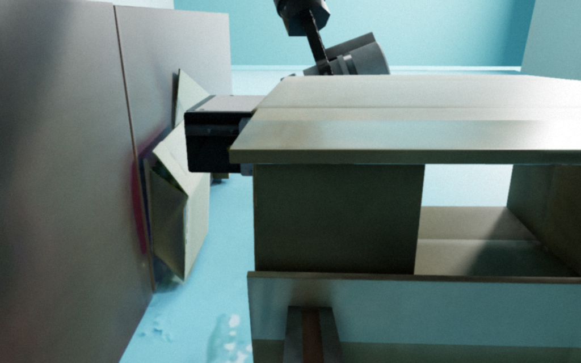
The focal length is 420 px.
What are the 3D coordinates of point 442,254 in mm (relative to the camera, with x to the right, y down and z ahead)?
(78, 37, 215)

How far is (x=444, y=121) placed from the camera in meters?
0.092

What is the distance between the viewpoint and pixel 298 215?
0.121m

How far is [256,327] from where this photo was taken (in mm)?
125

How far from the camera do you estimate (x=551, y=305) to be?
0.380 ft

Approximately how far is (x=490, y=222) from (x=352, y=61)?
0.857ft

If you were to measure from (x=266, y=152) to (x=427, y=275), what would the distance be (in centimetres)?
6.8

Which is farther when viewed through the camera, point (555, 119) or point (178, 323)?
point (178, 323)

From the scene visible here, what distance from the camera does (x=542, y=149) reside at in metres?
0.069

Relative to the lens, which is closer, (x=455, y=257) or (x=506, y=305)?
(x=506, y=305)

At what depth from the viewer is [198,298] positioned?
2.113 ft

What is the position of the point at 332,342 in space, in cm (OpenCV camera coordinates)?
(1.1, 4.1, 10.6)

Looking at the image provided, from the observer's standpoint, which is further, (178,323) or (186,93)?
(186,93)

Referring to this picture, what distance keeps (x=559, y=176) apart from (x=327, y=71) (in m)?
0.286

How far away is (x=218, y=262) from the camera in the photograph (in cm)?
73.9

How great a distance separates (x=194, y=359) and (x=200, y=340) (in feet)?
0.112

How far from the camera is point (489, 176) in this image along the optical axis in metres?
1.148
